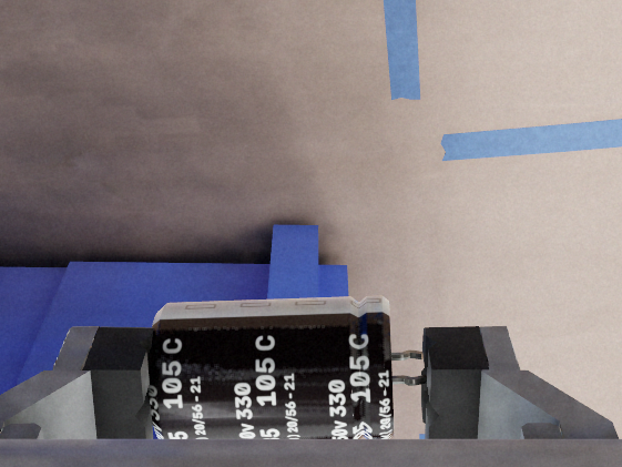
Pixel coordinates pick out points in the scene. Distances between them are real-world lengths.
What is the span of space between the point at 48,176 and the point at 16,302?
4.7cm

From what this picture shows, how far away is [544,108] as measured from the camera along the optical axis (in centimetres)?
39.1

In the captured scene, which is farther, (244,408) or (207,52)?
(207,52)

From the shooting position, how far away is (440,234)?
41.3cm

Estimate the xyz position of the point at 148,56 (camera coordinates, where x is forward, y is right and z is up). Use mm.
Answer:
(384, -55, 60)

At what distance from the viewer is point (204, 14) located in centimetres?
37.8

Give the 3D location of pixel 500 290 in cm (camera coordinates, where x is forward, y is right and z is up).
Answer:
(42.3, 7.0, -2.1)

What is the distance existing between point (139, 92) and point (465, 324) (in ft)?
0.486

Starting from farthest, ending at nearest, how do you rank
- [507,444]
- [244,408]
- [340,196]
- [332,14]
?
1. [340,196]
2. [332,14]
3. [244,408]
4. [507,444]

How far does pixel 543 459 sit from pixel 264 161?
26.4cm

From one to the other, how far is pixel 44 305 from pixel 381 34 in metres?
0.145

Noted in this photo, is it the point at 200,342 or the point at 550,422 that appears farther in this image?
the point at 200,342

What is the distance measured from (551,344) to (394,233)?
77mm

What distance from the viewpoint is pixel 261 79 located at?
1.271 feet

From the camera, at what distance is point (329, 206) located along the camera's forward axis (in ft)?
1.340

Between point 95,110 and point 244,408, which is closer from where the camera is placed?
point 244,408

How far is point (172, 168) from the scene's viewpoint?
402 millimetres

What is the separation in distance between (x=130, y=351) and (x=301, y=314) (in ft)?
0.097

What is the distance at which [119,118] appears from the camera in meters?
0.394

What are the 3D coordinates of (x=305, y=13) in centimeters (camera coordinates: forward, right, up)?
(37.7, -0.2, 7.3)

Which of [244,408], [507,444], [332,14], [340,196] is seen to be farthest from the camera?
[340,196]

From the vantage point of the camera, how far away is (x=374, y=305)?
0.199 metres

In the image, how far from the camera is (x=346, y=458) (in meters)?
0.147
